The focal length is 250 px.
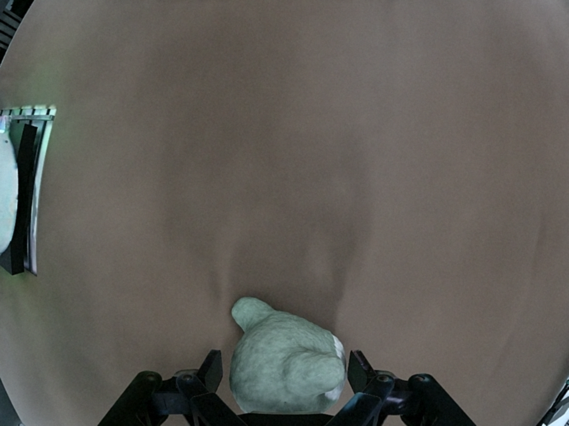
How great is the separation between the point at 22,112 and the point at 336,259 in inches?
16.33

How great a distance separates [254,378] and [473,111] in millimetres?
272

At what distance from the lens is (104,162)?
179mm

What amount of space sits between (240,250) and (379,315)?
12.3 cm

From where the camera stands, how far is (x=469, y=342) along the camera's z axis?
18.4 cm

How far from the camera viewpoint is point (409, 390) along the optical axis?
3.55 inches

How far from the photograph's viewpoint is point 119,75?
0.576 feet

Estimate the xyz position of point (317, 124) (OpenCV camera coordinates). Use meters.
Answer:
(0.024, -0.065, 0.177)

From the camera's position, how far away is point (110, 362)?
7.40 inches

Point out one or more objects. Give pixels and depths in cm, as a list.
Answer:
- green plush toy (280, 344): 12.4 cm

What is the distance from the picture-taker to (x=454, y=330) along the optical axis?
184 mm

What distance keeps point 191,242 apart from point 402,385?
16.9 cm

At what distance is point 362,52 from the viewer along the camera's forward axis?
0.17 metres

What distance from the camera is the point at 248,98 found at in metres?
0.18

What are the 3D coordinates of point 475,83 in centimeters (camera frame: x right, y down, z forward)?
(18.8, -12.7, 17.3)
